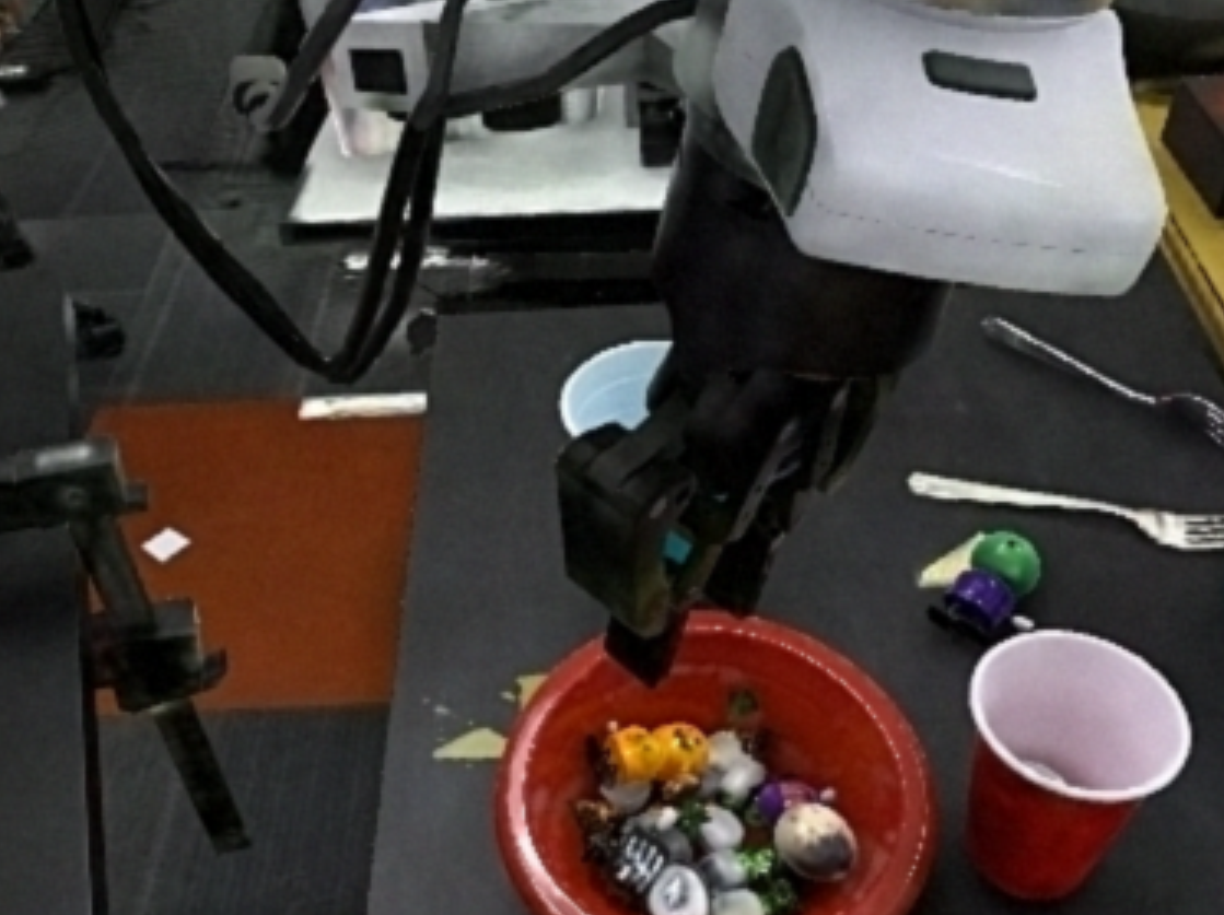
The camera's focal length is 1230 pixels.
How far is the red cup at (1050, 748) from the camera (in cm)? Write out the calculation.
Real size ≈ 10.6 cm
Opposite edges: (966, 845), (1132, 656)
Apparent size = √((1132 − 966)² + (845 − 656)²) = 252 px
Depth = focal length × real size ÷ apparent size = 1230 × 10.6 ÷ 252 = 51.7 cm
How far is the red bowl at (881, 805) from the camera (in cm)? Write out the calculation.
Real size ≈ 17.5 cm
Opposite edges: (521, 713), (912, 908)
Apparent size = √((912 − 521)² + (908 − 713)²) = 437 px
Depth = focal length × real size ÷ apparent size = 1230 × 17.5 ÷ 437 = 49.3 cm
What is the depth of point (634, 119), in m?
1.23
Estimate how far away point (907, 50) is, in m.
0.22
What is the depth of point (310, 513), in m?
1.77
